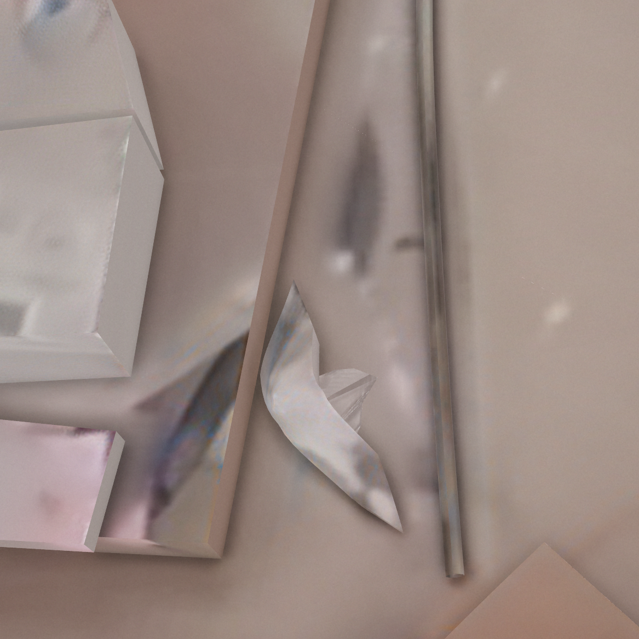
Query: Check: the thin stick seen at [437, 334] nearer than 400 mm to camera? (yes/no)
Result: No.
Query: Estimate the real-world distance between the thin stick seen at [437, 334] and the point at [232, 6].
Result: 232 mm.
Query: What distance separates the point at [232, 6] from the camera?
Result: 882 mm.
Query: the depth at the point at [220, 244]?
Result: 829 mm.
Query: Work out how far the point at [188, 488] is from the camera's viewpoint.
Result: 782 mm.
